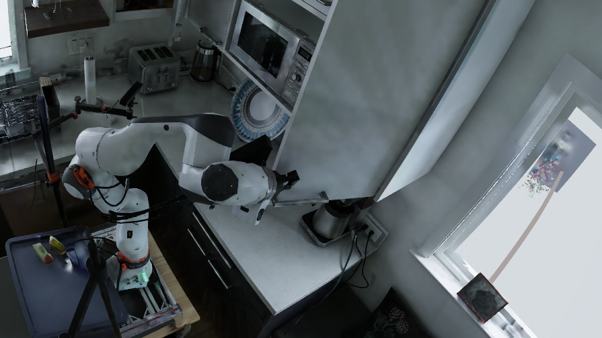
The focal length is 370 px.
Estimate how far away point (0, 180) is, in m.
1.323
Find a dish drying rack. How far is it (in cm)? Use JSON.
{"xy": [25, 113], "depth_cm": 154.3}
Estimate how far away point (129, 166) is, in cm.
77.8
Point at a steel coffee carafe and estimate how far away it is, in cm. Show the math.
Pixel: (322, 222)
Endpoints: (318, 209), (346, 224)
Size in the image = √((346 - 318)² + (224 - 209)²) = 32 px
Actual size ≈ 14.2 cm
Distance = focal length × actual size / size in the image = 370 × 14.2 / 32 = 164.2 cm
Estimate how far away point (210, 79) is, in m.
2.287
